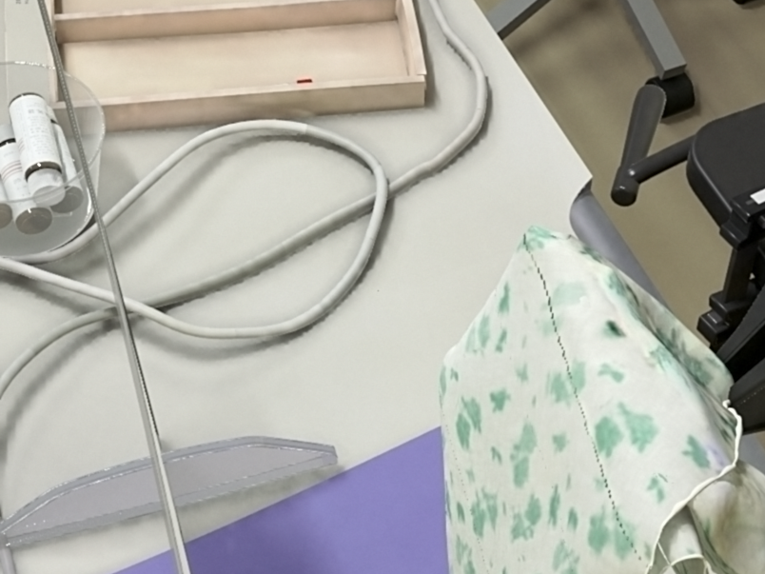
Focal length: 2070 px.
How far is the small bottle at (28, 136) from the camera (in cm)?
130.7
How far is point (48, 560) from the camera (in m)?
1.20
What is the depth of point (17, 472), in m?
1.23
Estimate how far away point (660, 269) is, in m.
2.29
